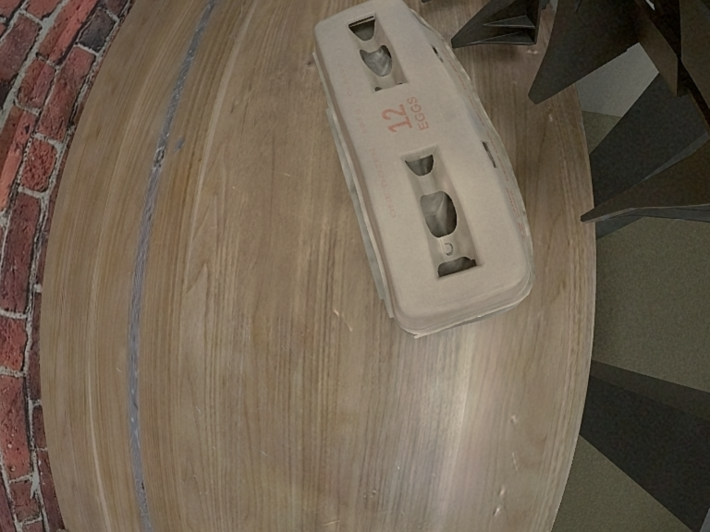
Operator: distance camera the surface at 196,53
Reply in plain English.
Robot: The camera is separated from the surface at 196,53 by 38.2 cm.
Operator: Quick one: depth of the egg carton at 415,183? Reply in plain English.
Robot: Along the camera's viewing axis, the egg carton at 415,183 is 22.8 cm out.
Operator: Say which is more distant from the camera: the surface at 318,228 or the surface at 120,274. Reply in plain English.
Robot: Given the surface at 318,228 and the surface at 120,274, the farther one from the lens is the surface at 120,274.
